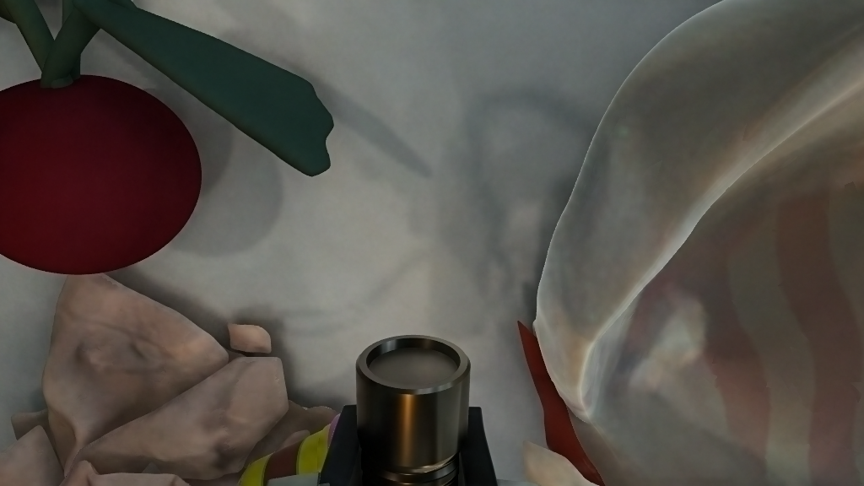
Looking down the gripper's axis, the fingertips are behind the red toy plant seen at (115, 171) by 31 mm.
Relative to the gripper, the red toy plant is on the left.
